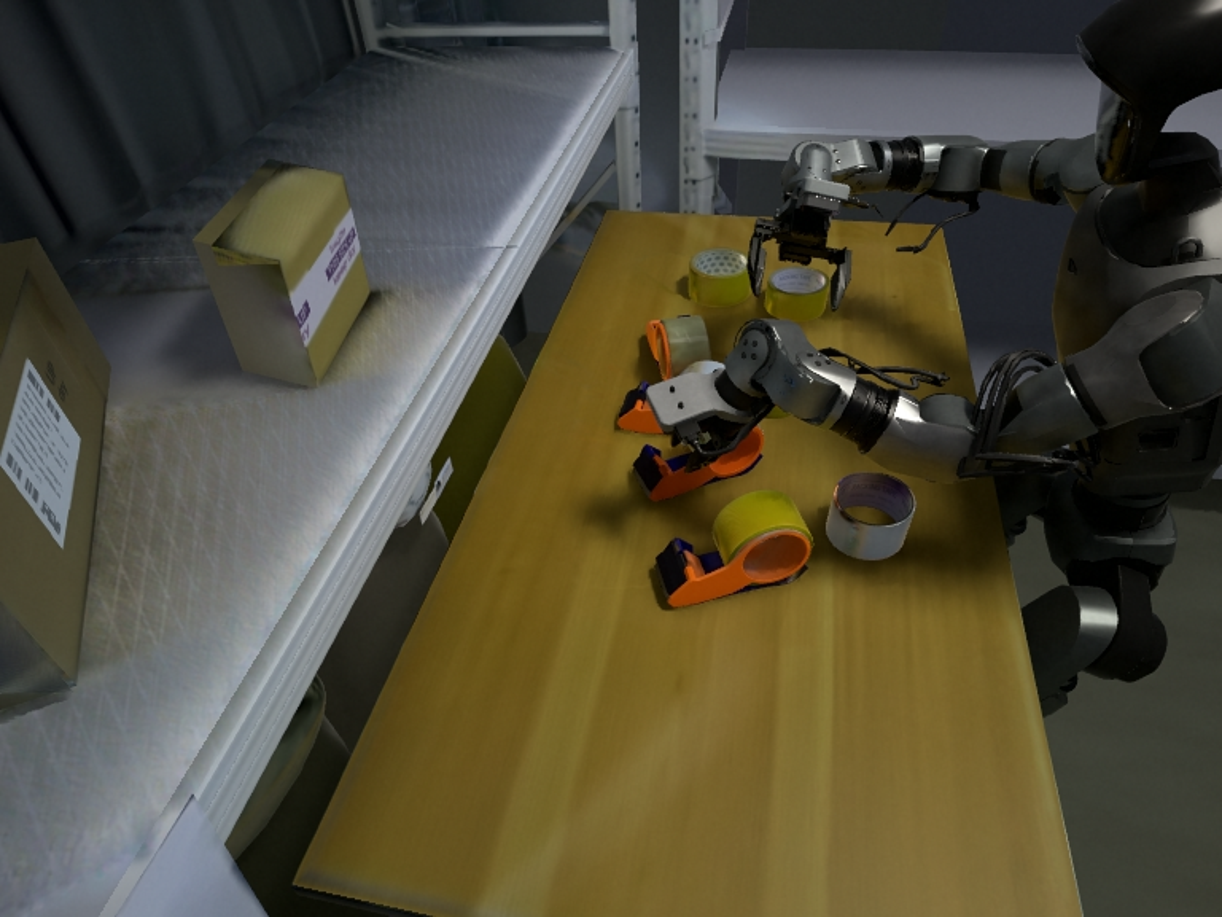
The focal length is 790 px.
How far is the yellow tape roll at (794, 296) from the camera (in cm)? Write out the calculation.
Physical size ≈ 8.9 cm
Edge pixels: (766, 289), (827, 297)
Size in pixels = √((827 − 766)² + (297 − 289)²) = 62 px
Depth = focal length × physical size / size in pixels = 790 × 8.9 / 62 = 113.4 cm
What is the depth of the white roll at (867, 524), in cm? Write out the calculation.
Physical size ≈ 9.9 cm
Edge pixels: (859, 558), (881, 473)
Size in pixels = √((881 − 859)² + (558 − 473)²) = 88 px
Depth = focal length × physical size / size in pixels = 790 × 9.9 / 88 = 88.9 cm
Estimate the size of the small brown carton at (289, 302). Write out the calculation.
Physical size ≈ 20.9 cm
Edge pixels: (259, 168), (309, 386)
Size in pixels = √((309 − 259)² + (386 − 168)²) = 224 px
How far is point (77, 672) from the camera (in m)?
0.48
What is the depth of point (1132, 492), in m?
0.83
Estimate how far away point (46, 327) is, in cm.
60.3
